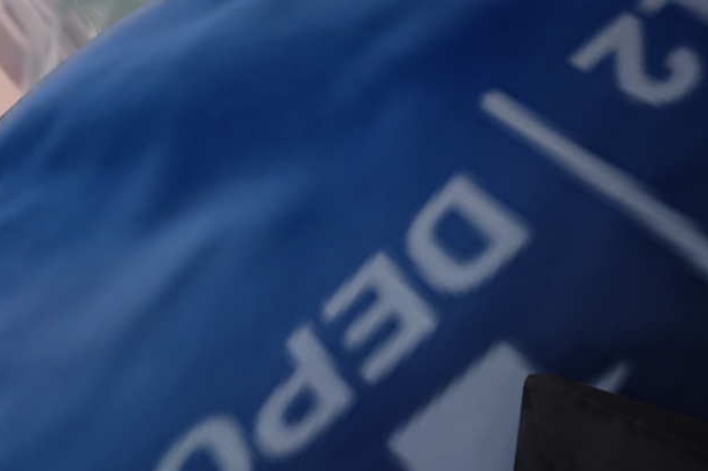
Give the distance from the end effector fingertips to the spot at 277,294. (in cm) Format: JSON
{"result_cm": 10.2}
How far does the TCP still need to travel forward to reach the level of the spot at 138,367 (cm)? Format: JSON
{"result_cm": 9.5}
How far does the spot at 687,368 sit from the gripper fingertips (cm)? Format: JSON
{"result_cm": 9.6}
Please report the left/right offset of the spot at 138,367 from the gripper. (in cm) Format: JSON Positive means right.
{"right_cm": -2.1}
